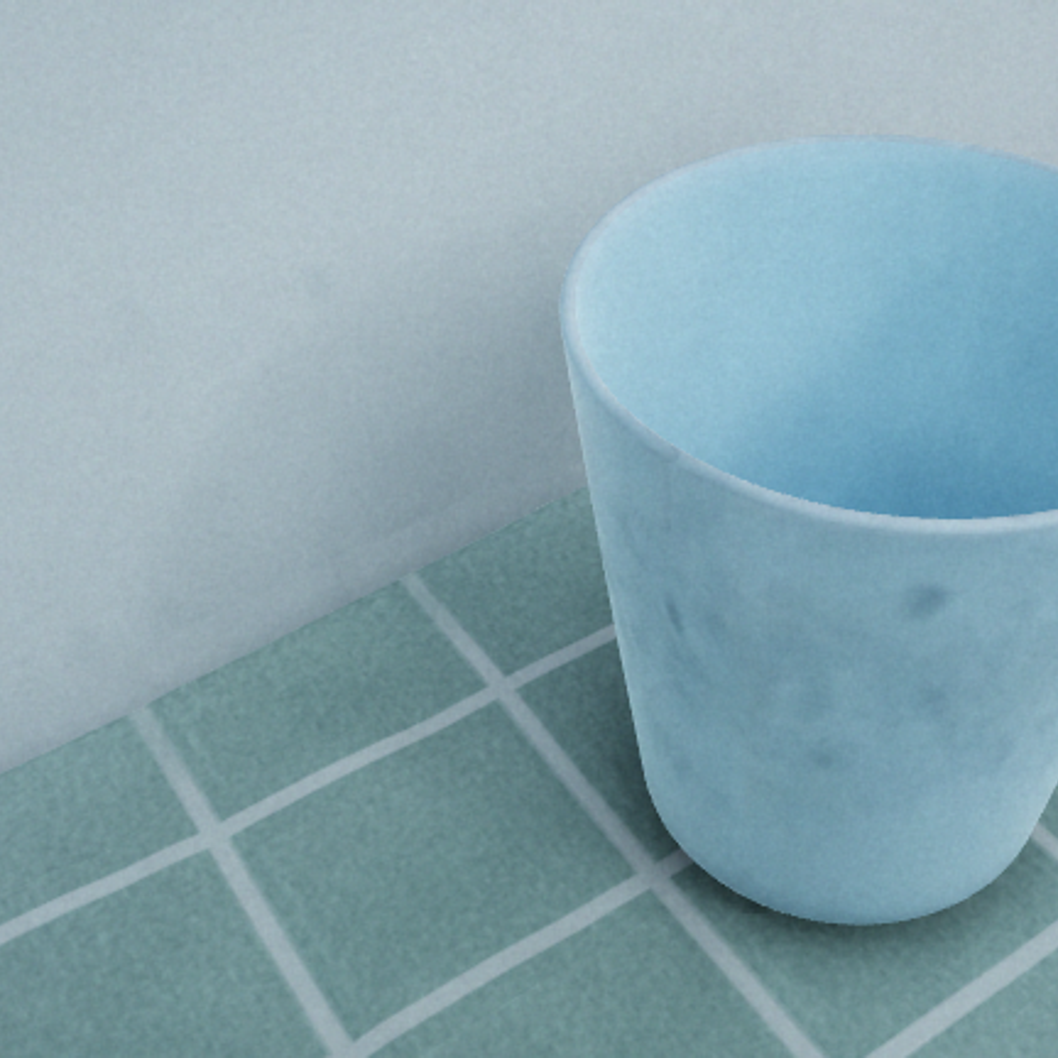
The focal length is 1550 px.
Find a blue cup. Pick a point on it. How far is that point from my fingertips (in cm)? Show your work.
Where the fingertips would meet: at (788, 865), depth ≈ 9.2 cm
Blue cup: at (968, 535), depth ≈ 14.2 cm
Ahead = object depth - fingertip depth = 14.2 - 9.2 = 5.0 cm
Right of the fingertips ≈ 2.1 cm
Down from the fingertips ≈ -1.9 cm
Straight-line distance = √(ahead² + right² + down²) = √(5.0² + 2.1² + (-1.9)²) = 5.7 cm
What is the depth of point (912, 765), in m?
0.171
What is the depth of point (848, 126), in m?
0.266
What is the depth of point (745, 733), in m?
0.175
